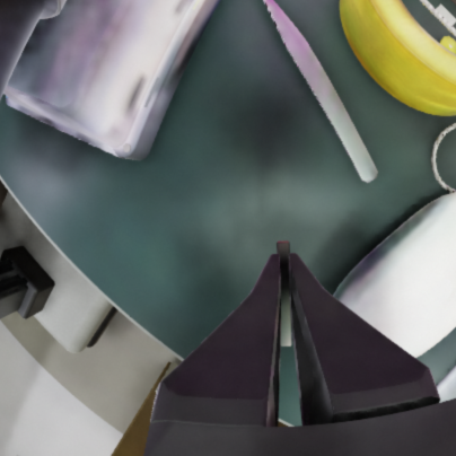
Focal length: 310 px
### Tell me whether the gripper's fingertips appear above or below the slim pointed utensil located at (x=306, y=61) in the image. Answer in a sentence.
The gripper's fingertips appear below the slim pointed utensil located at (x=306, y=61) in the image.

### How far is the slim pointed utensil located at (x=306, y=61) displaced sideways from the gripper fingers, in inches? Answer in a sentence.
I need to move sideways to line up with the slim pointed utensil located at (x=306, y=61), and the move is 0.6 inches to the right.

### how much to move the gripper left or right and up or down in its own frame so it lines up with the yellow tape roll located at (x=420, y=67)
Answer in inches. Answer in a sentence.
Move the gripper 2.4 inches to the right and 2.9 inches up.

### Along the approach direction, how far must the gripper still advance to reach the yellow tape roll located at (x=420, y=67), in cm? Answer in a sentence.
The axial distance from the jaws to the yellow tape roll located at (x=420, y=67) is 3.8 centimeters.

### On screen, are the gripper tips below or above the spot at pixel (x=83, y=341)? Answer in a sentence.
The gripper tips appear above the spot at pixel (x=83, y=341) in the camera image.

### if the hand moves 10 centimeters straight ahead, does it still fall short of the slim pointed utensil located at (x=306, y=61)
nope

